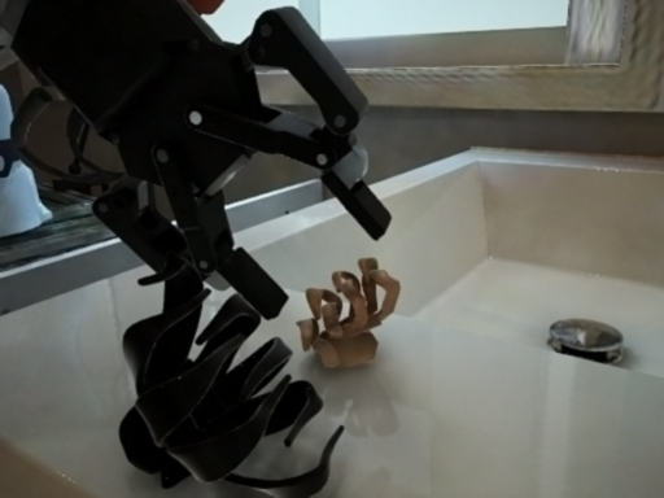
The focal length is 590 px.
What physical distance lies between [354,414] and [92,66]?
0.590 ft

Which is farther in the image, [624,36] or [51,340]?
[624,36]

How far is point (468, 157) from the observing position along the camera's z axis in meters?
0.894

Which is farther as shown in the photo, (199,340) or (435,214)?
(435,214)

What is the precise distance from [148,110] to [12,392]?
0.148 metres

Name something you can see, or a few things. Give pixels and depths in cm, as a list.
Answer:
- brown hair clip (350, 348): 29.7 cm

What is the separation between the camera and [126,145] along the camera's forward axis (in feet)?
0.918

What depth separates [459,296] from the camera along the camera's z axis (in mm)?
694

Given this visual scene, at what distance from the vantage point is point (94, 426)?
0.252 meters

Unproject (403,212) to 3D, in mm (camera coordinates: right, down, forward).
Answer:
(82, -42, 678)

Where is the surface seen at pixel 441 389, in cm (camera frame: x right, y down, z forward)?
(5.0, 6.5, 27.2)

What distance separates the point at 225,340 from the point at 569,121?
30.77 inches

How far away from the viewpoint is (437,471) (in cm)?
21.8

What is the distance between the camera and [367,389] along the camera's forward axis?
0.274 metres

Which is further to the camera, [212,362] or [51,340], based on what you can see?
[51,340]

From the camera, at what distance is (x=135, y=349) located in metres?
0.190

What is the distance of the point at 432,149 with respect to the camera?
1017 mm

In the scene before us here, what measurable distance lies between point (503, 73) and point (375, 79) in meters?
0.227
